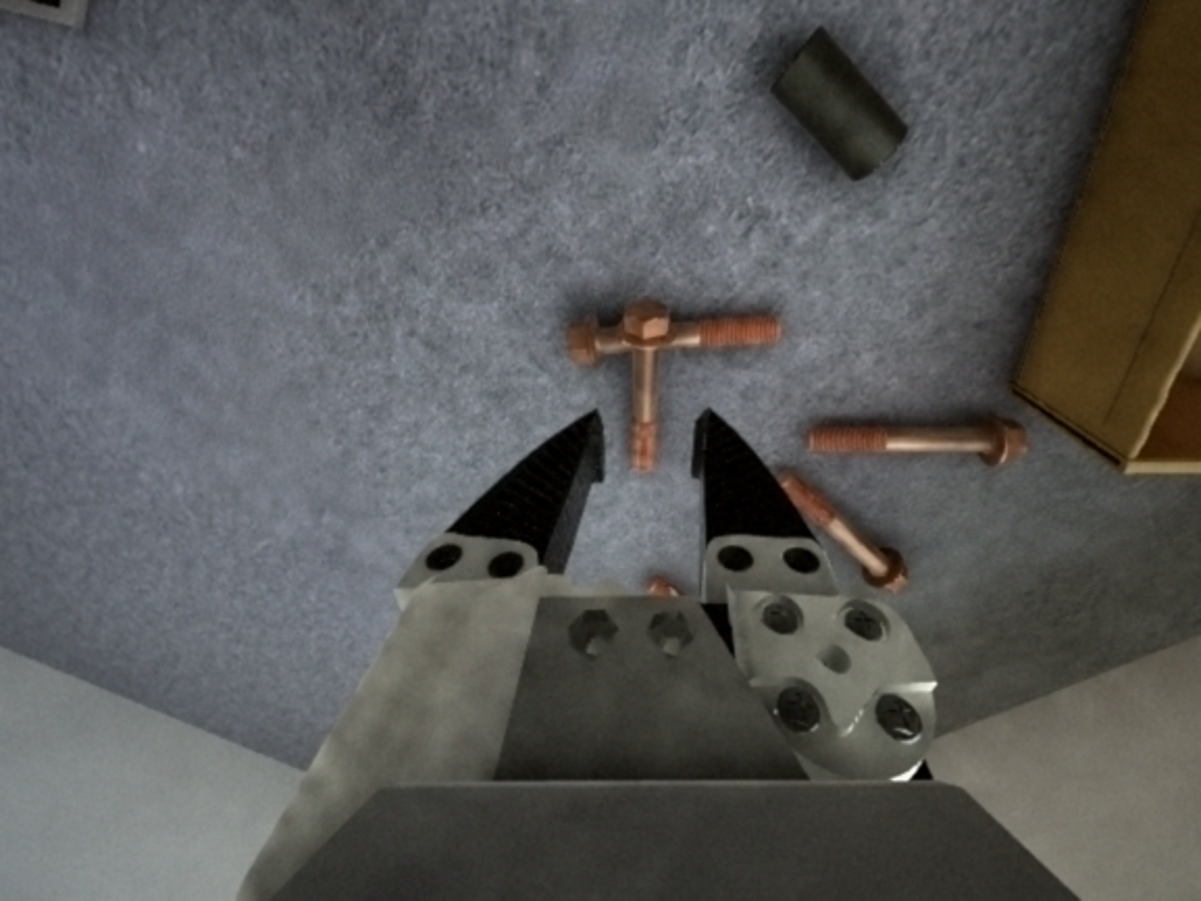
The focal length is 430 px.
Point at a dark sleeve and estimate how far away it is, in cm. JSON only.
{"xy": [810, 80], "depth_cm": 11.0}
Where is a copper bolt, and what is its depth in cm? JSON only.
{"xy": [637, 331], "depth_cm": 13.4}
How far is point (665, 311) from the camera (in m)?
0.135
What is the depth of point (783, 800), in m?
0.025
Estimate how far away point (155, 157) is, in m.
0.146
